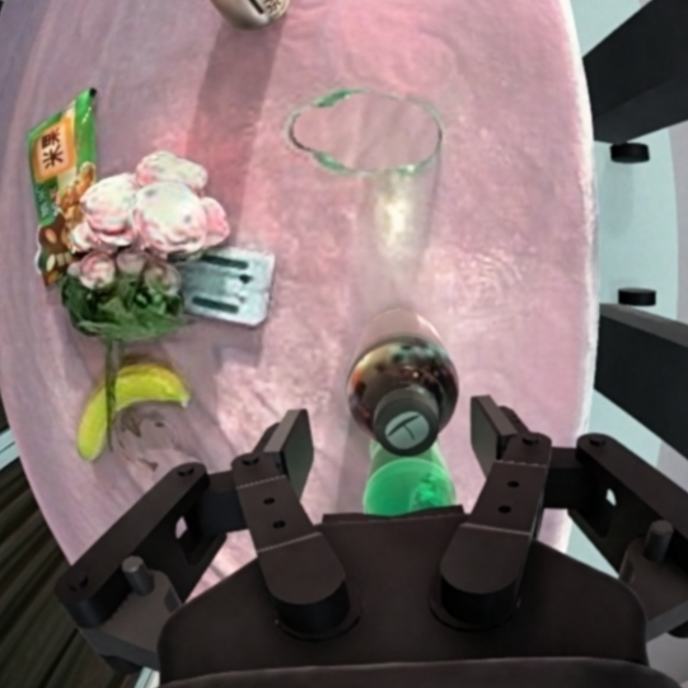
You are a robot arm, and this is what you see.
what is distance between the yellow banana at <150, 383> and the tea bottle at <253, 0>
Use centimeters.
35.0
In this image, is the yellow banana at <150, 383> over 20 cm away from the camera? Return a boolean.
true
Quick sanity check: the spot at pixel <219, 261> more than 70 cm out from the camera? Return a boolean.
false
How far into the scene is the tea bottle at <253, 0>, counting from the camera? Use centimeters.
24.5
I'd like to know the distance between the spot at pixel <625, 448> and the brown bottle at <403, 354>. Use centimeters.
12.3
